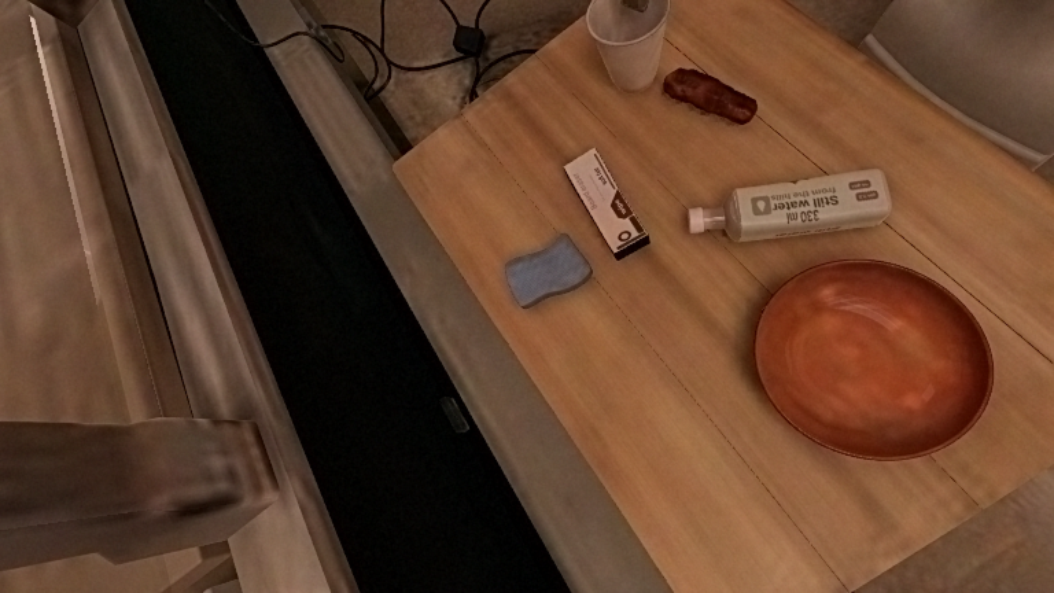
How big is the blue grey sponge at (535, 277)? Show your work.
Actual span ≈ 10.7 cm
Edge pixels: (511, 290), (581, 254)
Span in pixels = √((581 - 511)² + (290 - 254)²) = 79 px
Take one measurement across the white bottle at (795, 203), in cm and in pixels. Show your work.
Actual span ≈ 6.3 cm
Edge pixels: (793, 181), (800, 234)
Span in pixels = √((800 - 793)² + (234 - 181)²) = 53 px
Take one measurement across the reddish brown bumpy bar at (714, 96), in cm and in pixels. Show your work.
Actual span ≈ 13.3 cm
Edge pixels: (665, 77), (756, 112)
Span in pixels = √((756 - 665)² + (112 - 77)²) = 97 px
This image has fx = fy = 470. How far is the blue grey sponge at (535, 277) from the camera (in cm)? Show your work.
Distance from the camera = focal length · actual span / span in pixels = 470 · 10.7 / 79 = 63.7 cm
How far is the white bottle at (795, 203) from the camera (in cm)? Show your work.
Distance from the camera = focal length · actual span / span in pixels = 470 · 6.3 / 53 = 55.9 cm
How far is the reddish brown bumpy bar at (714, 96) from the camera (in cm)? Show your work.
Distance from the camera = focal length · actual span / span in pixels = 470 · 13.3 / 97 = 64.4 cm
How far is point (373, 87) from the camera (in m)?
1.500
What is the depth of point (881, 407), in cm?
49.9
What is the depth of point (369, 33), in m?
1.573
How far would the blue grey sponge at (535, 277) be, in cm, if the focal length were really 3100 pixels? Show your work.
Distance from the camera = focal length · actual span / span in pixels = 3100 · 10.7 / 79 = 419.9 cm
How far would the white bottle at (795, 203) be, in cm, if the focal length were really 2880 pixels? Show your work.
Distance from the camera = focal length · actual span / span in pixels = 2880 · 6.3 / 53 = 342.3 cm
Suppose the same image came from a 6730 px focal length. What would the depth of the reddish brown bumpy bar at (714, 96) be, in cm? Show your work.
Distance from the camera = focal length · actual span / span in pixels = 6730 · 13.3 / 97 = 922.8 cm
